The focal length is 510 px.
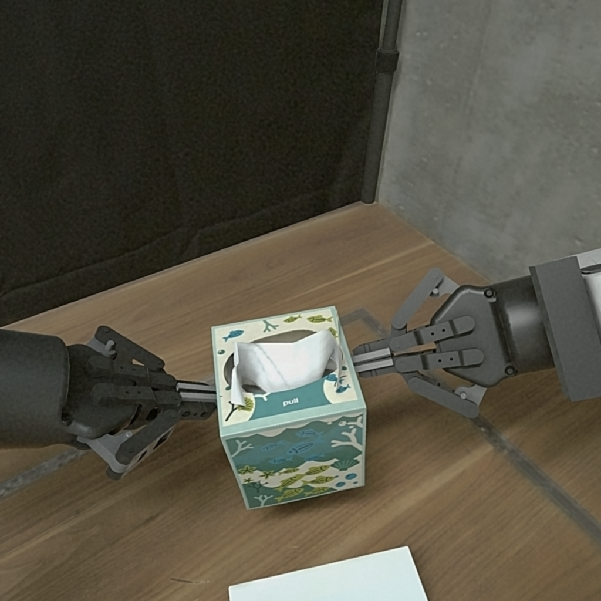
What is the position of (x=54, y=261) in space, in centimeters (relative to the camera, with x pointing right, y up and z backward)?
(-35.1, 5.6, -73.1)

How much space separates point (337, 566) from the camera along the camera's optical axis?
43.4 cm

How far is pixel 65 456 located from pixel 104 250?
30.9 cm

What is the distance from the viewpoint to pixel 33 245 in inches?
27.58

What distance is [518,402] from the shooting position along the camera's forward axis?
0.660 meters

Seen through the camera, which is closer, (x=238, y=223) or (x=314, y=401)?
(x=314, y=401)

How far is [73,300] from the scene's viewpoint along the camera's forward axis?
799 millimetres

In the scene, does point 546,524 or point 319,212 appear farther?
point 319,212

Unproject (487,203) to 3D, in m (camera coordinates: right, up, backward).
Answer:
(0.292, 0.151, -0.799)

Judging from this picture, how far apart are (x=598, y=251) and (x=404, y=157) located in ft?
1.929

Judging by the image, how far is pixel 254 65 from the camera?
2.385 ft

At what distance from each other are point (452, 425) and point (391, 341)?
0.882 feet

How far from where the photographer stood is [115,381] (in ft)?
1.206

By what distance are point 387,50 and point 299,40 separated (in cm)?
15.6

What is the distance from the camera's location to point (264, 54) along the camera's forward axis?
726mm

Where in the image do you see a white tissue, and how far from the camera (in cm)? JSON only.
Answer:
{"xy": [254, 360], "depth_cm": 39.9}

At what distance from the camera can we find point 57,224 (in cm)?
70.1

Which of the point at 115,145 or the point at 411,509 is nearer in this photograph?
the point at 411,509
